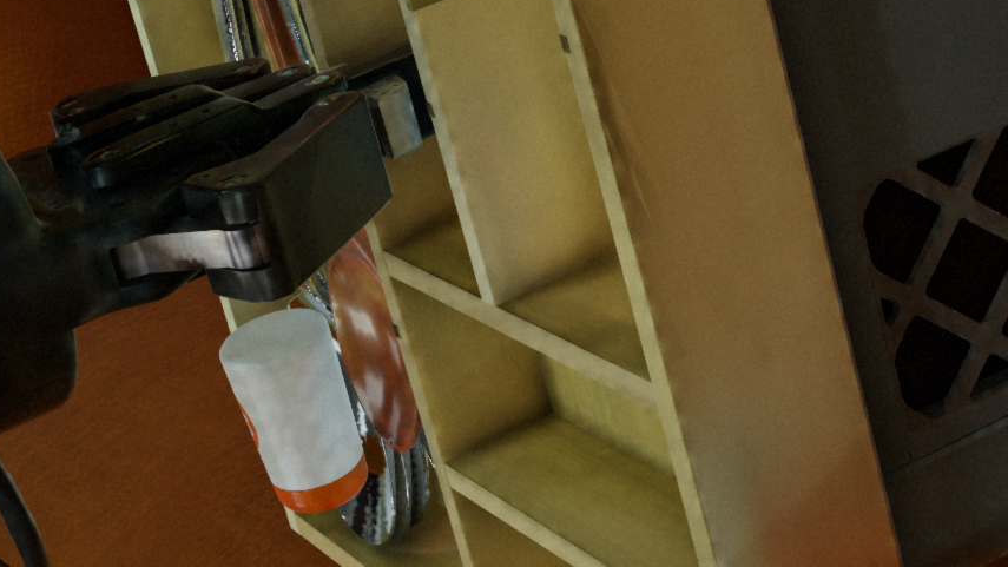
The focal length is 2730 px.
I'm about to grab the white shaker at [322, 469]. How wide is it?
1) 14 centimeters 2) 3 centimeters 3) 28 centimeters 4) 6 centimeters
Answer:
2
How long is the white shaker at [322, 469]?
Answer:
6 centimeters.
